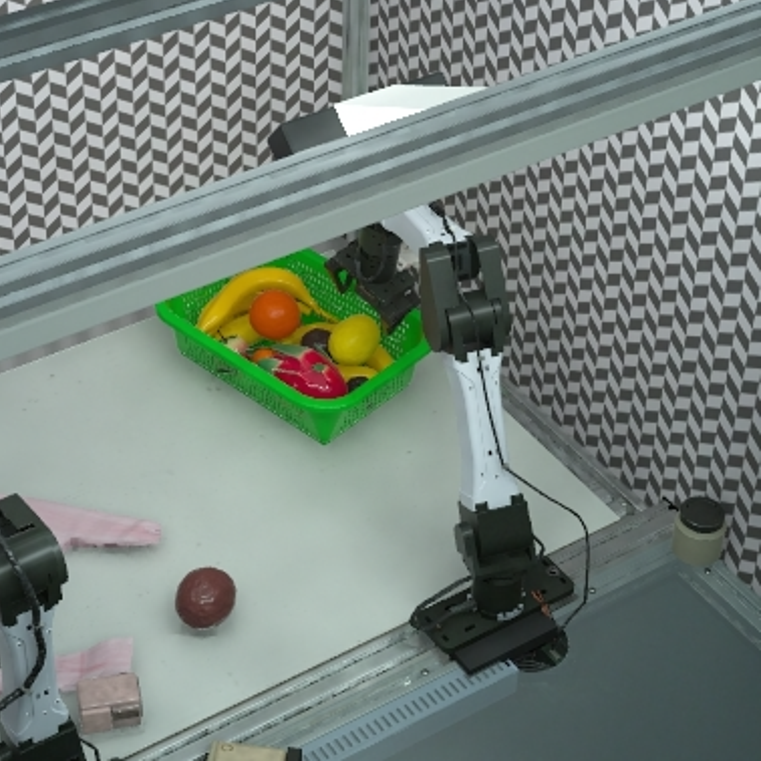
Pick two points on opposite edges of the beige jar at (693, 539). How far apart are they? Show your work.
Actual size ≈ 6.3 cm
Edge pixels: (672, 534), (722, 547)
Apparent size = sqrt((722 - 672)^2 + (547 - 534)^2) = 52 px
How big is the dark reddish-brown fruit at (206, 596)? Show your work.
Actual size ≈ 7.5 cm
Edge pixels: (206, 567), (206, 630)
Apparent size = 630 - 567 = 63 px
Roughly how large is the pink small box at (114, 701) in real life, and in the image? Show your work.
Actual size ≈ 7.2 cm
Edge pixels: (78, 708), (140, 697)
Apparent size = sqrt((140 - 78)^2 + (708 - 697)^2) = 63 px
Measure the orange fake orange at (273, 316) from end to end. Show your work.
Actual size ≈ 7.2 cm
Edge pixels: (273, 289), (273, 340)
Apparent size = 340 - 289 = 51 px
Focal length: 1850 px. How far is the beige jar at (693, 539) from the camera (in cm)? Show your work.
Distance = focal length * actual size / apparent size = 1850 * 6.3 / 52 = 224.1 cm
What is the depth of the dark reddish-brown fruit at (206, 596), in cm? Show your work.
Distance = focal length * actual size / apparent size = 1850 * 7.5 / 63 = 220.2 cm
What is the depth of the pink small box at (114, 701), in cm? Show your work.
Distance = focal length * actual size / apparent size = 1850 * 7.2 / 63 = 211.4 cm
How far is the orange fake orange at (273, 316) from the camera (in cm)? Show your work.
Distance = focal length * actual size / apparent size = 1850 * 7.2 / 51 = 261.2 cm
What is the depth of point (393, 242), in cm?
239.5
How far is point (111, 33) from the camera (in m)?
1.174
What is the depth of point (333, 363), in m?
2.571
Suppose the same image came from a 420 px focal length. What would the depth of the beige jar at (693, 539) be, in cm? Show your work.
Distance = focal length * actual size / apparent size = 420 * 6.3 / 52 = 50.9 cm
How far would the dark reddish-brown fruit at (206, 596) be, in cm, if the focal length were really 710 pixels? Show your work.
Distance = focal length * actual size / apparent size = 710 * 7.5 / 63 = 84.5 cm
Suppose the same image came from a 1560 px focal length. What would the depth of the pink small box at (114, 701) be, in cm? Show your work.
Distance = focal length * actual size / apparent size = 1560 * 7.2 / 63 = 178.3 cm
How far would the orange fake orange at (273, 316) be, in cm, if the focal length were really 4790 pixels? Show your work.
Distance = focal length * actual size / apparent size = 4790 * 7.2 / 51 = 676.2 cm
